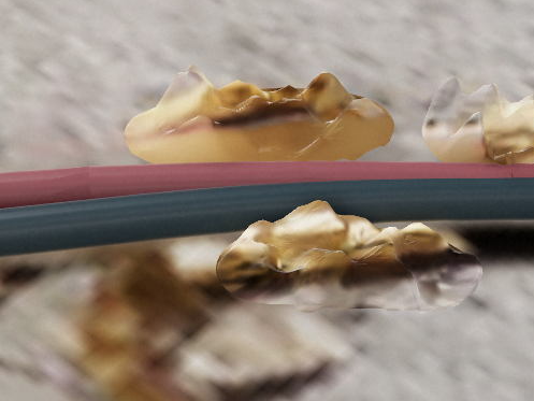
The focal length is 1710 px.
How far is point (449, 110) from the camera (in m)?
0.548
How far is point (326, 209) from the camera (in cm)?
50.4
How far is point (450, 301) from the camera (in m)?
0.510
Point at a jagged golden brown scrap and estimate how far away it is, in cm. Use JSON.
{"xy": [333, 255], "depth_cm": 49.9}
